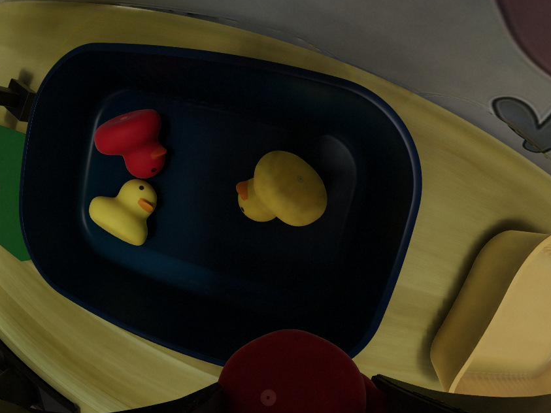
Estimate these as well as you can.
- With respect to the TCP, which is closer, the yellow rubber duck seen at [295, 180] or the small stand seen at [23, 95]? Reply in plain English.
- The closer one is the yellow rubber duck.
